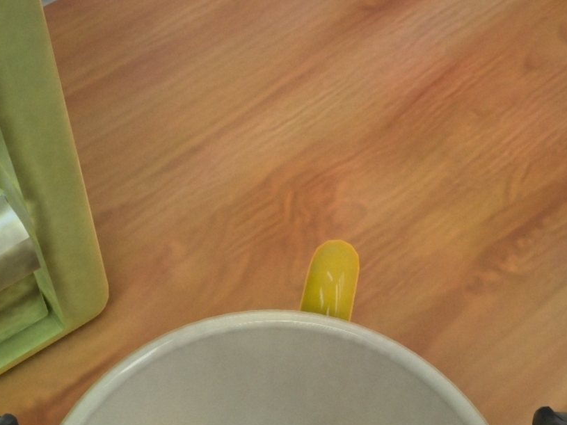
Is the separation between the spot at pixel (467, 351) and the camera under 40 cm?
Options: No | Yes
Yes
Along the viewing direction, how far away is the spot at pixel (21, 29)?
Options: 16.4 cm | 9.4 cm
16.4 cm
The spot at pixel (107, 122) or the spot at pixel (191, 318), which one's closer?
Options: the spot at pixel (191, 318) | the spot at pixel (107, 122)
the spot at pixel (191, 318)
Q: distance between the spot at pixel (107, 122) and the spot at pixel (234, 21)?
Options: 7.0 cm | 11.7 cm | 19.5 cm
7.0 cm
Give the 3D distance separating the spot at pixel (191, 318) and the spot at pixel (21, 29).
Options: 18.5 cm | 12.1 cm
12.1 cm
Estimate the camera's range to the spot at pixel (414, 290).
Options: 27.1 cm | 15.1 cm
27.1 cm
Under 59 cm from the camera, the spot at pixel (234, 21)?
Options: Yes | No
Yes
